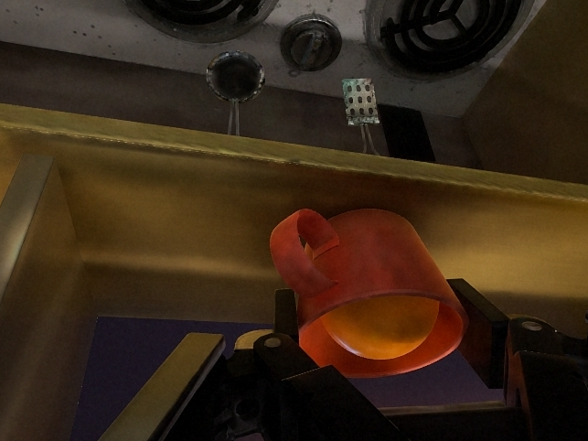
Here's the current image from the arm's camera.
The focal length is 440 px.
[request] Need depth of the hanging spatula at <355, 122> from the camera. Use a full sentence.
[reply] The hanging spatula at <355, 122> sits 32.2 centimeters from the camera.
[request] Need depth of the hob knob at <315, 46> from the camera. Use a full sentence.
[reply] The hob knob at <315, 46> sits 35.6 centimeters from the camera.
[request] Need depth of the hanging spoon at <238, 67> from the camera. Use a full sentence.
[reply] The hanging spoon at <238, 67> sits 31.4 centimeters from the camera.
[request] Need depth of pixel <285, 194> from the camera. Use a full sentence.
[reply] Pixel <285, 194> sits 15.1 centimeters from the camera.
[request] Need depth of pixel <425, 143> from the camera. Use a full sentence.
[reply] Pixel <425, 143> sits 41.8 centimeters from the camera.
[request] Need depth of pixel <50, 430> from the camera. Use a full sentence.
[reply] Pixel <50, 430> sits 16.1 centimeters from the camera.
